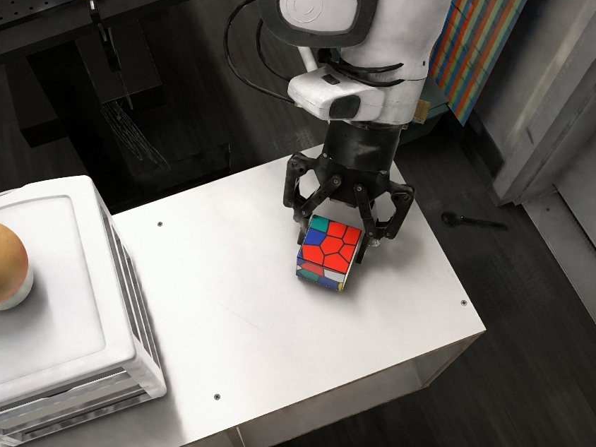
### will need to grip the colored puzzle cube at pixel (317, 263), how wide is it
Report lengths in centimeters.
approximately 5.9 cm

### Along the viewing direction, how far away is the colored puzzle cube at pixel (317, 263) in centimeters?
approximately 70.9 cm

